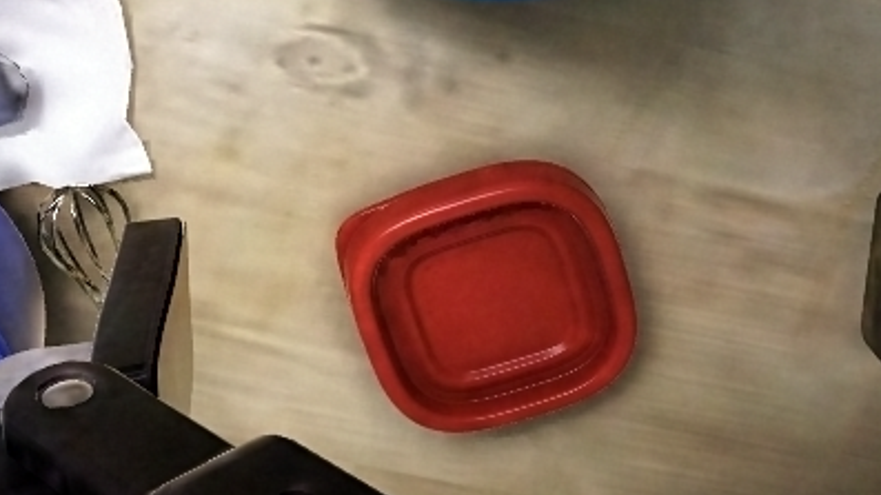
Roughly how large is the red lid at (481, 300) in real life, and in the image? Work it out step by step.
Real size ≈ 6.7 cm
Edges: (361, 340), (623, 253)
Apparent size = √((623 - 361)² + (340 - 253)²) = 276 px
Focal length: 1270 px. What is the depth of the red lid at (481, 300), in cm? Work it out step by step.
Depth = focal length · real size / apparent size = 1270 · 6.7 / 276 = 30.8 cm
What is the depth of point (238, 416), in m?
0.33
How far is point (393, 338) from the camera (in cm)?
31.7
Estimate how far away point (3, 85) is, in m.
0.29
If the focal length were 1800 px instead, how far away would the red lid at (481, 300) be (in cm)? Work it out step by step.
Depth = focal length · real size / apparent size = 1800 · 6.7 / 276 = 43.7 cm
